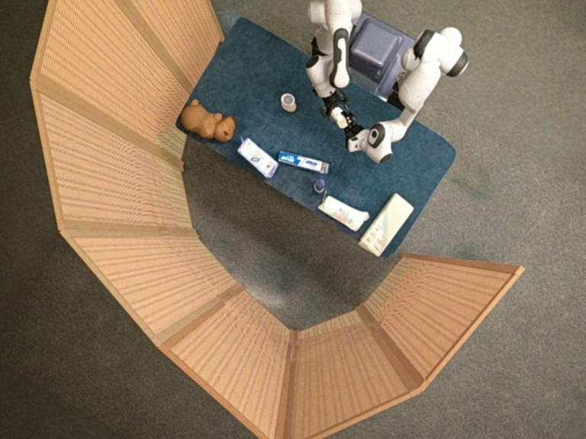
Operator: Distance of the brown capybara plush at pixel (197, 122) from the lens? I need it in m. Just the number.
Robot: 2.18
Operator: Tell me the depth offset from the folding screen at pixel (123, 227) to the cream flat packet at pixel (344, 211). I need it in m. Just the number.
Robot: 0.42
Operator: Depth to the cream rectangular package at pixel (380, 229), please. I need it in m. Just the number.
Robot: 2.19
